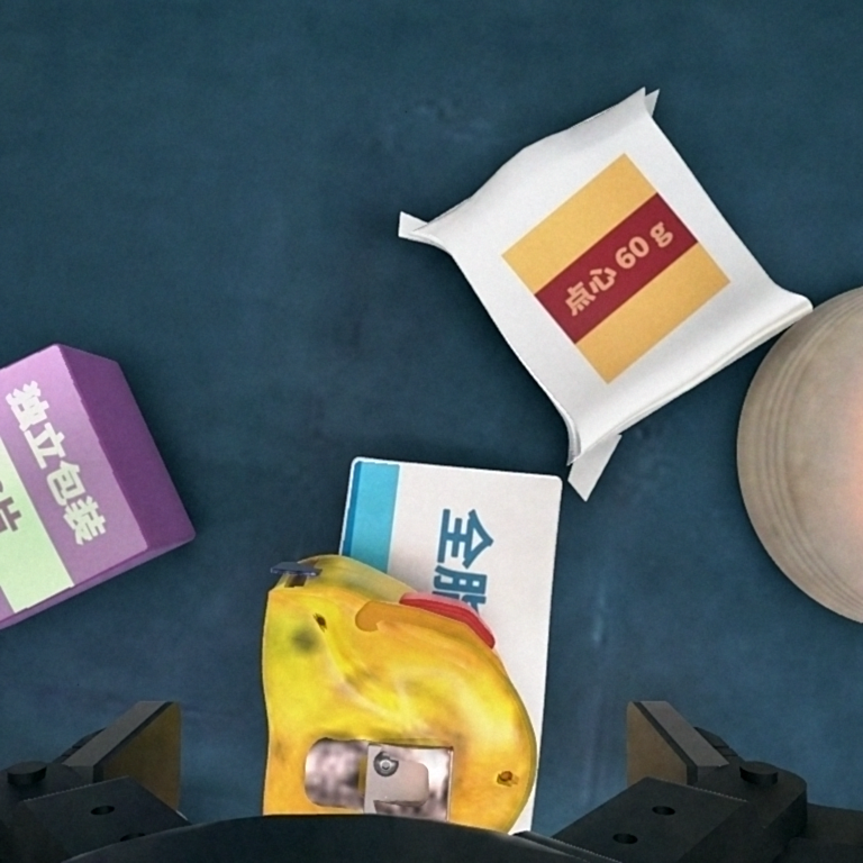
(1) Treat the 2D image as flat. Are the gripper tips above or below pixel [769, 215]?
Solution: below
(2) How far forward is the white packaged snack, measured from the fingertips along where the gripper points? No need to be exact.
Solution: 9 cm
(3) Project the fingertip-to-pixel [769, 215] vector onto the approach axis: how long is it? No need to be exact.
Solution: 11 cm
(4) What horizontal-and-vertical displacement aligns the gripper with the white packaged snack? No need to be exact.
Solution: 5 cm right; 13 cm up
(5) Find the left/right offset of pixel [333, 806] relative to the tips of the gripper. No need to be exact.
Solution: 2 cm left
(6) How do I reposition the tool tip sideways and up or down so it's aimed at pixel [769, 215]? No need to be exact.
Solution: 12 cm right; 14 cm up
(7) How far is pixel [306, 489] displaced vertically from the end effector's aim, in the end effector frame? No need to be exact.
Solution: 5 cm up
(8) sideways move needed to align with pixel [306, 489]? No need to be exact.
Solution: 4 cm left
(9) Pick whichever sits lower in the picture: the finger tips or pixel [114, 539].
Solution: the finger tips
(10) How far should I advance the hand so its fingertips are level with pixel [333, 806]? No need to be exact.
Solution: 3 cm
